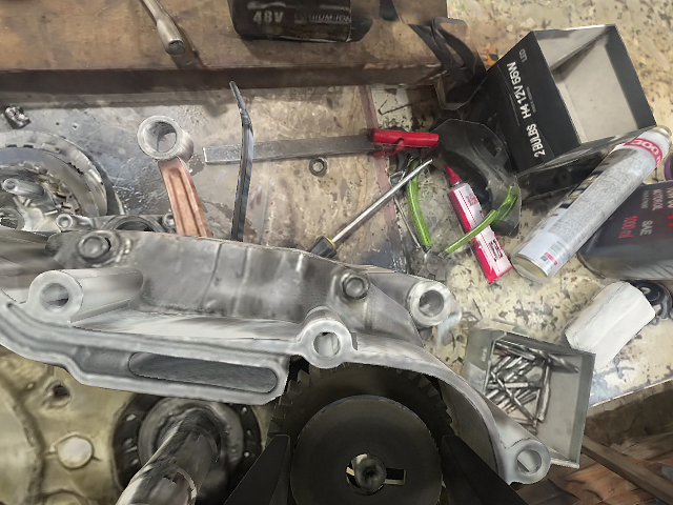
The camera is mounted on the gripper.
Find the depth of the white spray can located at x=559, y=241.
307 millimeters
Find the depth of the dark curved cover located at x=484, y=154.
299 millimeters
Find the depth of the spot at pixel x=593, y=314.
327 millimeters
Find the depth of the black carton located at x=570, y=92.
331 millimeters
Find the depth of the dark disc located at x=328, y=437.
88 millimeters
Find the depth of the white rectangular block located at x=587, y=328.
319 millimeters
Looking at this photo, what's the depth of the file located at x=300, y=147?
291 millimeters
